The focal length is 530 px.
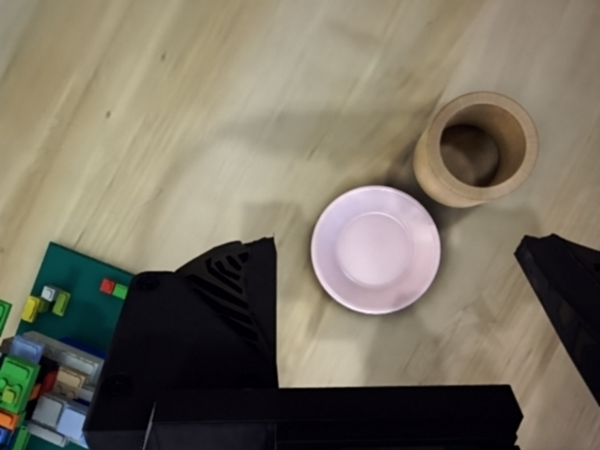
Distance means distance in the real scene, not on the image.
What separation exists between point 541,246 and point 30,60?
0.344 m

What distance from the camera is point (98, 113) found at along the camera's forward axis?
1.175 feet

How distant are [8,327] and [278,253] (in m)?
0.191

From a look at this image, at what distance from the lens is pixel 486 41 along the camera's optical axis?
337mm

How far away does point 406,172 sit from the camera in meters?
0.339

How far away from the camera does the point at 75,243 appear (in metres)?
0.357

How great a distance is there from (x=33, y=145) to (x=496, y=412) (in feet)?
1.157

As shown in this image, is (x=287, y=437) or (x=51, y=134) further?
(x=51, y=134)

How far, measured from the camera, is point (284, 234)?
0.344m

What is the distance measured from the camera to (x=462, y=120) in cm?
31.8

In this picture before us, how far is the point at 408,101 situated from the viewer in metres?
0.340

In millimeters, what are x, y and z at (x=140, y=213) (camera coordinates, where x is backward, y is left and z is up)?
(-353, 107, 8)

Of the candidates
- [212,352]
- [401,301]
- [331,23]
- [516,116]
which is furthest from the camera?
[331,23]

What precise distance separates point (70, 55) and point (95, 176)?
8.5cm

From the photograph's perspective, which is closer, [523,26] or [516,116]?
[516,116]

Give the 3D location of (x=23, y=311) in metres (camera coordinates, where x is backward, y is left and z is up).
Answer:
(-0.358, 0.188, -0.059)

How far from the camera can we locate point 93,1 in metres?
0.361

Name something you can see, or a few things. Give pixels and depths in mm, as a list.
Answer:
- pink plate (375,253): 335 mm
- brown wooden container (471,170): 327 mm
